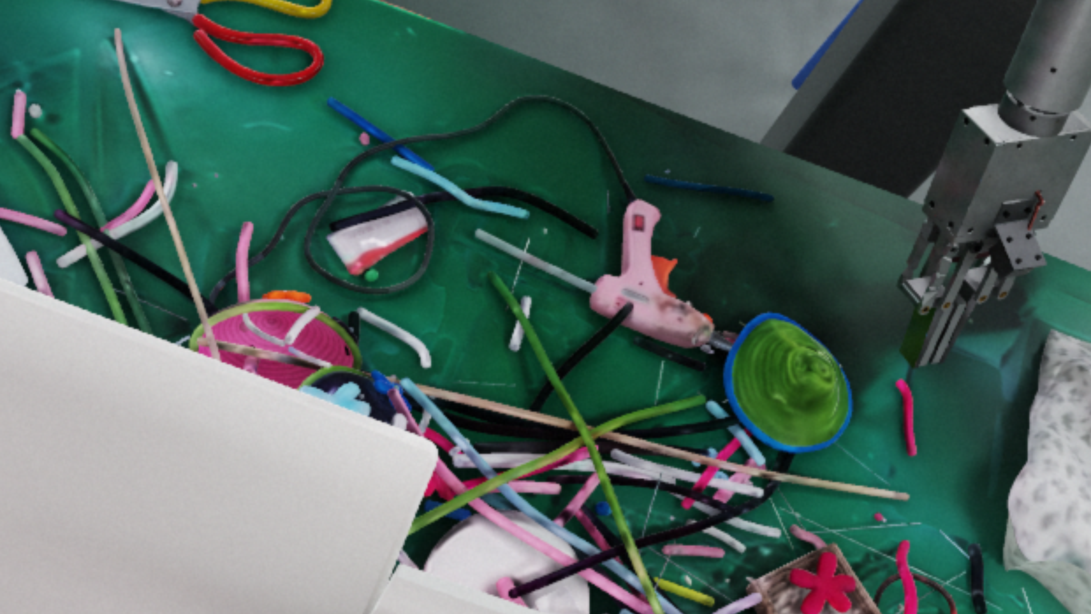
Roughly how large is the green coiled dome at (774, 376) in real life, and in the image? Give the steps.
Real span ≈ 11.5 cm
Endpoints: (737, 339), (837, 439)
Span in the image = √((837 - 737)² + (439 - 339)²) = 141 px
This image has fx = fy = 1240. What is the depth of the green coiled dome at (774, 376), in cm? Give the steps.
Distance = focal length × real span / span in the image = 1240 × 11.5 / 141 = 101.1 cm
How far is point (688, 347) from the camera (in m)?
0.99
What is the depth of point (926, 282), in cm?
89.5
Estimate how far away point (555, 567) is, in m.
0.88
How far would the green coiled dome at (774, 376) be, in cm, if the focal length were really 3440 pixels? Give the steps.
Distance = focal length × real span / span in the image = 3440 × 11.5 / 141 = 280.6 cm
